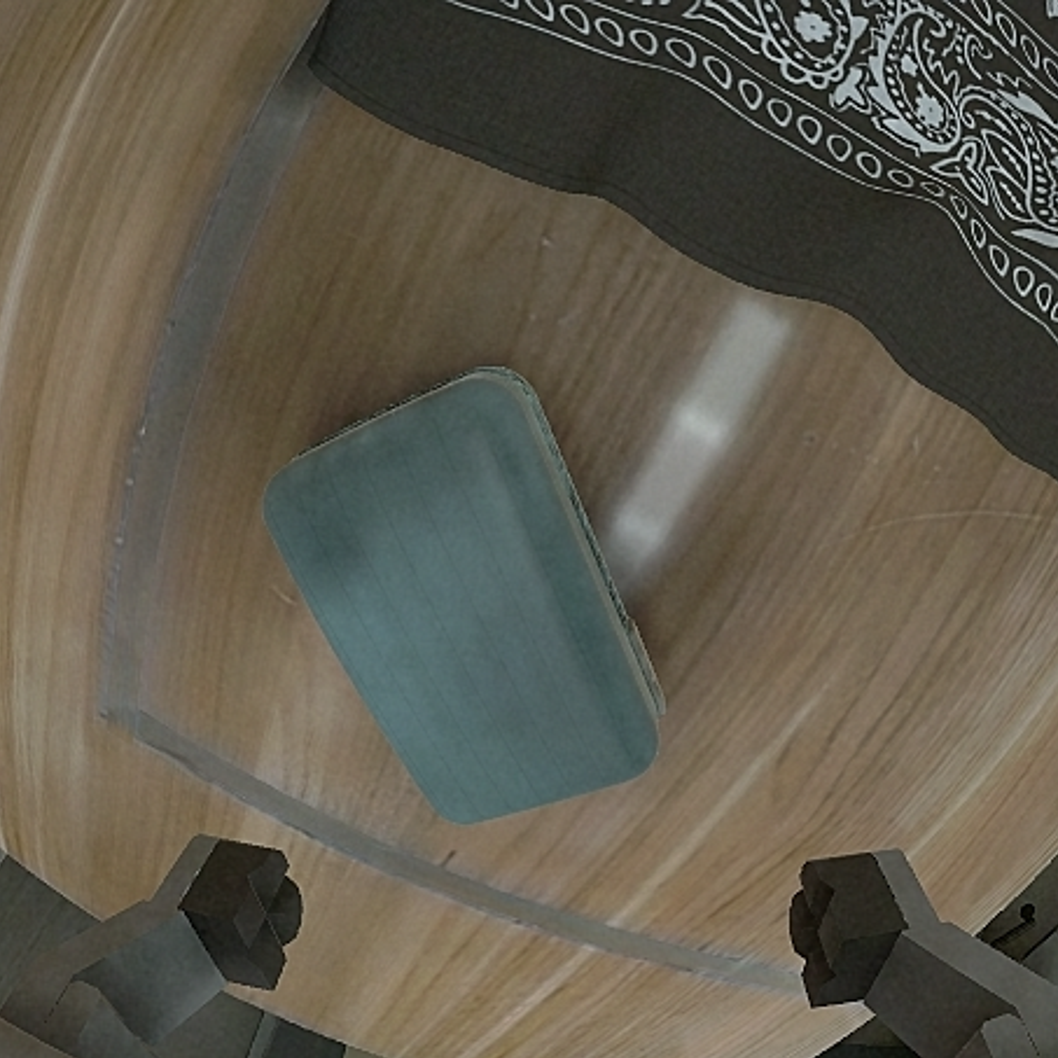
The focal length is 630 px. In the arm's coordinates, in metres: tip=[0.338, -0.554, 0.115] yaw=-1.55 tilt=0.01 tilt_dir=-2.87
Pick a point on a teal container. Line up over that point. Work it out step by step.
Teal container: at (433, 594)
Going straight down, the gripper lands at: (556, 661)
Gap right in the picture ≈ -0.029 m
Gap up in the picture ≈ 0.018 m
Picture right, in the arm's axes = (cos(yaw), sin(yaw)) = (cos(-1.55), sin(-1.55)) = (0.021, -1.000)
Picture up, in the arm's axes = (-sin(yaw), cos(yaw)) = (1.000, 0.021)
Move = gap right × picture right + gap up × picture up = -0.029 × (0.021, -1.000) + 0.018 × (1.000, 0.021) = (0.017, 0.029) m
Target = tip + move = (0.338, -0.554) + (0.017, 0.029) = (0.355, -0.525) m
Length of the move = √(0.017² + 0.029²) = 0.034 m
Lined up already (within 0.02 m)? 0.034 ≥ 0.02, so no
